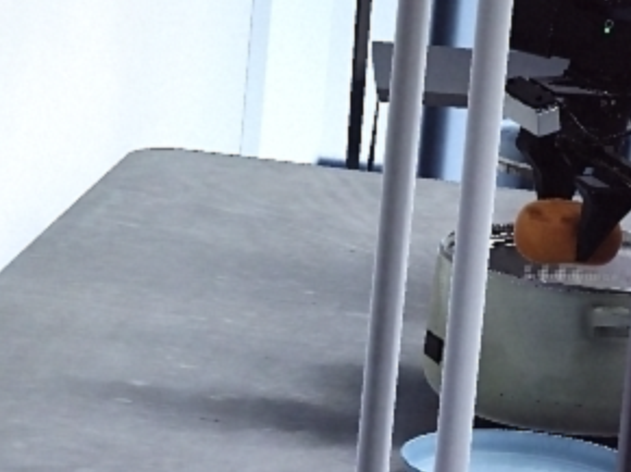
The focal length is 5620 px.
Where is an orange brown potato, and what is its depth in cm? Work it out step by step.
Location: (545, 236)
Endpoints: (566, 263), (569, 200)
Apparent size = √((569 - 566)² + (263 - 200)²) = 63 px
Physical size ≈ 5.2 cm
Depth = focal length × physical size / apparent size = 5620 × 5.2 / 63 = 463.9 cm
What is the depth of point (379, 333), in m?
3.543
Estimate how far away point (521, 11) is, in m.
4.490
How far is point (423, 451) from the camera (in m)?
4.517
